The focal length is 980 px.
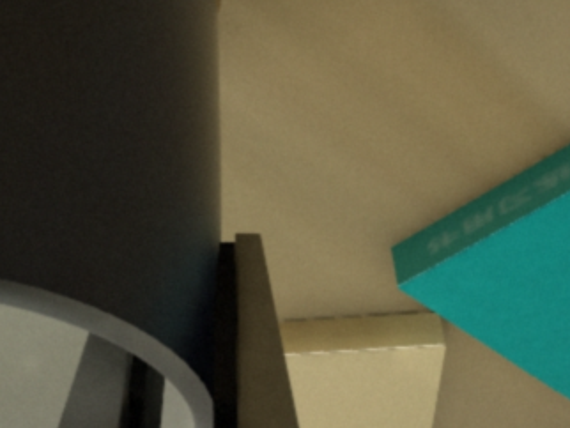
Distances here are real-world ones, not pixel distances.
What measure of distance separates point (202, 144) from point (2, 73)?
3.6cm

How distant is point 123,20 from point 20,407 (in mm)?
76

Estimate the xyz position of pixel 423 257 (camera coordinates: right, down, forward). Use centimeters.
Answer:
(4.5, 1.4, 32.4)

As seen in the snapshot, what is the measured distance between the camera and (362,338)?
14.22 inches

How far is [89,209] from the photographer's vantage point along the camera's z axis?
123 millimetres

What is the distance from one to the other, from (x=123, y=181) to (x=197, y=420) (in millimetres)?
35

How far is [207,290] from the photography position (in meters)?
0.141

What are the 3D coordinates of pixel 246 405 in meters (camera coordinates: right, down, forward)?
(-0.005, 0.023, 0.119)

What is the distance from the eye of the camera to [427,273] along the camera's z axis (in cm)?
32.1

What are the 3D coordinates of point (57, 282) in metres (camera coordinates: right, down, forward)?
(-0.027, 0.008, 0.114)

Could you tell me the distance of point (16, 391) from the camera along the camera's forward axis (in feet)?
0.590

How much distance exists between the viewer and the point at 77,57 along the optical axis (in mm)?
136

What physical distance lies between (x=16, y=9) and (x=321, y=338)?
0.242 m

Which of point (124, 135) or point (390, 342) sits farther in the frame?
point (390, 342)

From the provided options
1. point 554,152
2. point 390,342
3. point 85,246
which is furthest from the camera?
point 390,342

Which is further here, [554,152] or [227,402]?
[554,152]

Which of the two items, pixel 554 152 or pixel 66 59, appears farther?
pixel 554 152

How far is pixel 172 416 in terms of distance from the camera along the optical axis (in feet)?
0.519

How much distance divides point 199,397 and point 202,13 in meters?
0.074

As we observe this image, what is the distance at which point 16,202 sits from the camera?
0.118m

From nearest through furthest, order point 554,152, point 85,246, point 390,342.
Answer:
point 85,246 → point 554,152 → point 390,342

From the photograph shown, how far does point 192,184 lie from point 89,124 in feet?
0.066

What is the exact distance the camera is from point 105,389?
0.396 ft
